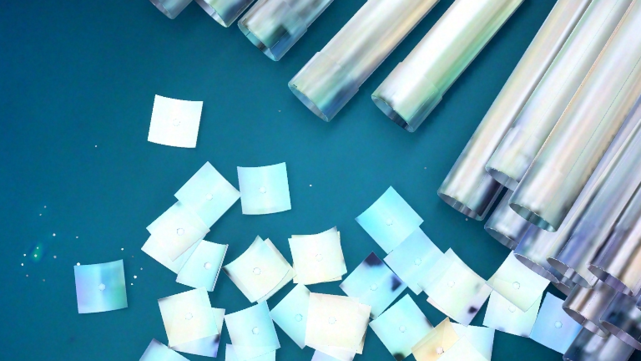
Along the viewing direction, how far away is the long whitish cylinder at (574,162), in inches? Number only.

17.1

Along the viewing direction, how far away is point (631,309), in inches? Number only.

16.7

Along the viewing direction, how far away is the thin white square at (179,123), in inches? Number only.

18.8

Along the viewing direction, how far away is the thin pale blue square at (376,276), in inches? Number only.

18.4

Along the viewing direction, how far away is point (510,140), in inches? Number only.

17.7

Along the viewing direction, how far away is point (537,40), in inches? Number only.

18.4

